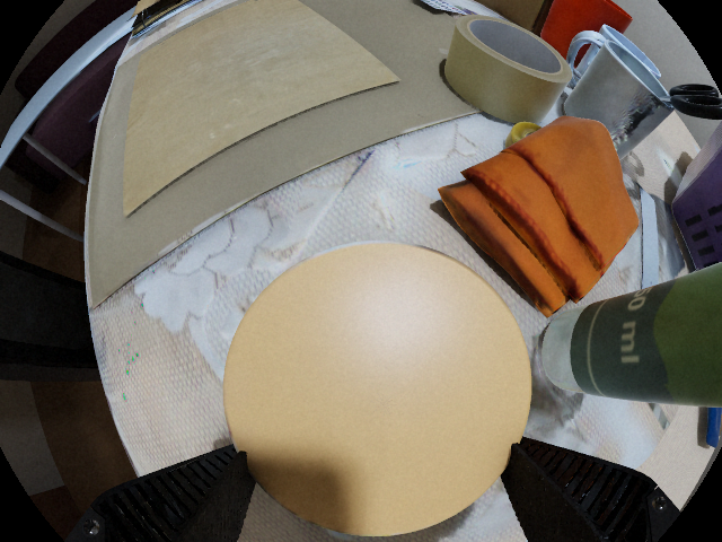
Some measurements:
how much farther is the light tan board at 188,71 compared to the orange folded cloth at 527,198
1: 4.0 centimetres 2: 7.3 centimetres 3: 2.2 centimetres
Answer: 2
I need to know which of point 161,183 and the grey brown sheet at 422,63 is farther from the camera.
1: point 161,183 2: the grey brown sheet at 422,63
Answer: 2
Depth check: is the thick light orange disc at 344,385 in front of point 602,433 from the camera's point of view?
1: No 2: Yes
Answer: 2
Find the distance between the long flat strip at 644,198 and the camera.
1: 15.3 centimetres 2: 7.0 centimetres
Answer: 1
Which is the more faraway one, point 518,11 or point 463,321?
1: point 463,321 2: point 518,11
Answer: 2
How far does the camera sit from point 618,244?
1: 5.8 centimetres 2: 11.5 centimetres
Answer: 2
Quick one: depth of point 255,498?
1: 19.5 centimetres 2: 10.8 centimetres 3: 35.3 centimetres
Answer: 2
How far back from the lens is point 345,238?
1: 21.3 centimetres 2: 14.5 centimetres
Answer: 2
